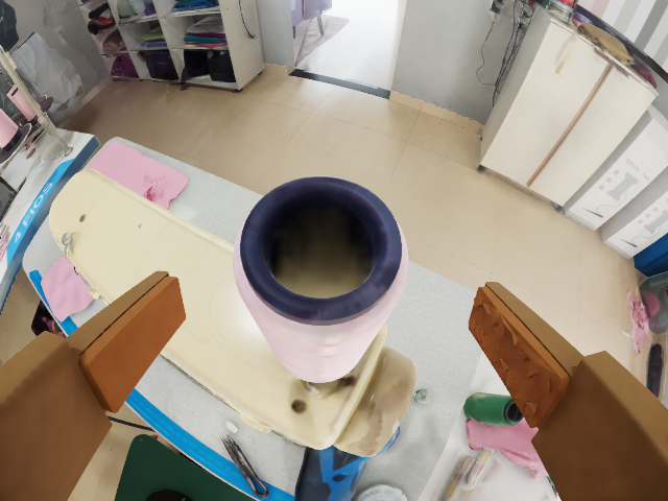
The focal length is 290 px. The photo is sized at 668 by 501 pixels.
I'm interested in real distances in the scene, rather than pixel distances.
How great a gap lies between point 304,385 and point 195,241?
4.61 inches

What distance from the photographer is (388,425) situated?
149 mm

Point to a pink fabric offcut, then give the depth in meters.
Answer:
[70, 289], 0.372 meters

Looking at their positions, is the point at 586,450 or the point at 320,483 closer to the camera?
the point at 586,450

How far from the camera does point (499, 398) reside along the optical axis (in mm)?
287

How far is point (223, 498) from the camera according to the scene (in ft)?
1.98

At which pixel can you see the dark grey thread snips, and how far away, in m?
(234, 452), 0.290 m

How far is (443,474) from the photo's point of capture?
1.028 feet

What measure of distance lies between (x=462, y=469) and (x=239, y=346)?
0.38 metres

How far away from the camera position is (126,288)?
0.545 feet

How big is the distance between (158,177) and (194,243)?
0.40 m

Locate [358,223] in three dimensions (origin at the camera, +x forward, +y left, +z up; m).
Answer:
(0.066, -0.006, 0.006)

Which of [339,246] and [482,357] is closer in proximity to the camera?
[339,246]

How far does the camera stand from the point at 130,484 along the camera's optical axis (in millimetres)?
577

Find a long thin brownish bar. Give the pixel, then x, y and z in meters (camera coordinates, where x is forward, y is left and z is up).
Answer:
(462, 470), at (0.305, -0.185, -0.315)

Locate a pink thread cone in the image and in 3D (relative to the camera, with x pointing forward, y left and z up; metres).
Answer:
[321, 284], at (0.129, 0.005, -0.015)

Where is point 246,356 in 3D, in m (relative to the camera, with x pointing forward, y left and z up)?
(0.152, 0.049, -0.060)

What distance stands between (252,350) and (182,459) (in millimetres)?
880

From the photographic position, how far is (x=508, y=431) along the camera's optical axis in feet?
1.03

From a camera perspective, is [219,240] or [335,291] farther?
[219,240]

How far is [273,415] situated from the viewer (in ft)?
0.47
